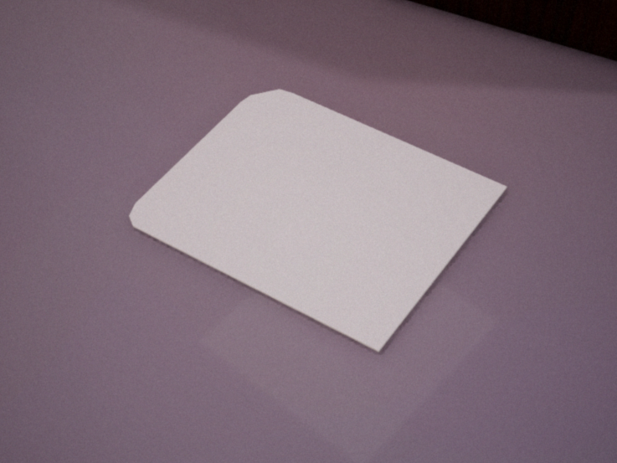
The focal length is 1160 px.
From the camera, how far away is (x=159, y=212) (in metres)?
0.441

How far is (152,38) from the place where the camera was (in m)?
0.507

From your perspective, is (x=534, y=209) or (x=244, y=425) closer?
(x=244, y=425)

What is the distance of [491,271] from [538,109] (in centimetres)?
8.7

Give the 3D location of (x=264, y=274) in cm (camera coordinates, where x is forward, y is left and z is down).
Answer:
(42.2, 1.6, 1.6)

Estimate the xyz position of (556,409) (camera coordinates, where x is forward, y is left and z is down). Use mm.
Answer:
(386, -82, 59)

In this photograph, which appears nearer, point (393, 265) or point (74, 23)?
point (393, 265)

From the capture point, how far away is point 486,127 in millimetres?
468

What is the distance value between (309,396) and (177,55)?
0.179 meters

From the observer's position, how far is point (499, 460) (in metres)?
0.375

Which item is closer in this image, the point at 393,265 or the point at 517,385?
the point at 517,385

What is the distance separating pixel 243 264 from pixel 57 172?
9.0 cm

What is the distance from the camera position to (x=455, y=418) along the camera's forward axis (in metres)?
0.385

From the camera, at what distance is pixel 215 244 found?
16.96 inches

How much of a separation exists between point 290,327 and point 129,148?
11.0 centimetres

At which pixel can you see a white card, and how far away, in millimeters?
(297, 234), 433 millimeters

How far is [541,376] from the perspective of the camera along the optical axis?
15.52 inches

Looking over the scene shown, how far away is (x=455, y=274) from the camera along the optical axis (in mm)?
422
